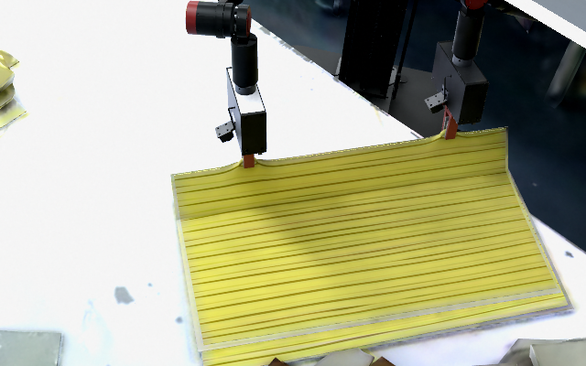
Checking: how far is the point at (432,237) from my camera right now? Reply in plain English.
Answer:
5 feet or so.
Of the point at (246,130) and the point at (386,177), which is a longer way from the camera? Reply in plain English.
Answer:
The point at (386,177) is the more distant one.
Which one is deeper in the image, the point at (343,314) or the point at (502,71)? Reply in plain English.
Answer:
The point at (502,71) lies farther out.
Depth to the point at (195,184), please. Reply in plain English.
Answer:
The camera is 5 feet from the point at (195,184).
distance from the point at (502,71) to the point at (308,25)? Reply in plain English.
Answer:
Around 2 feet, point to point.
